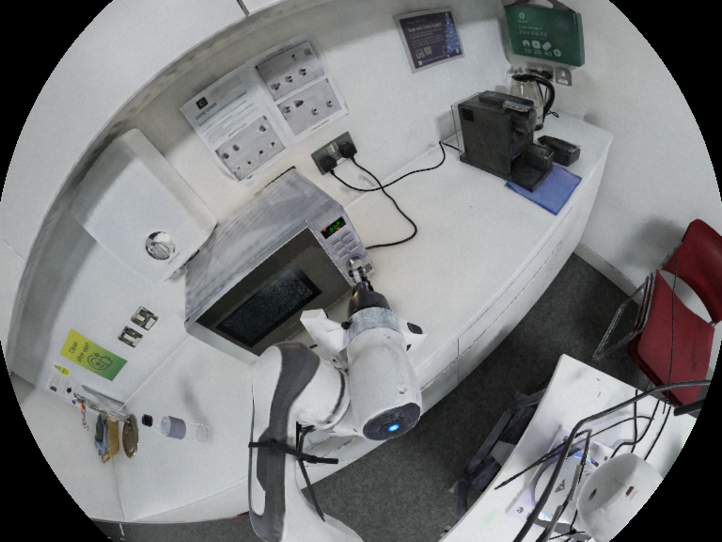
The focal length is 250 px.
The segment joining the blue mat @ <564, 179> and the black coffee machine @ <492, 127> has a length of 31.2 centimeters.
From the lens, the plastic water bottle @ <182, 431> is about 45.4 centimeters away.
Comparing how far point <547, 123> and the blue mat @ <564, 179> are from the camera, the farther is point <547, 123>.
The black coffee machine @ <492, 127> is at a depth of 58.8 centimeters.
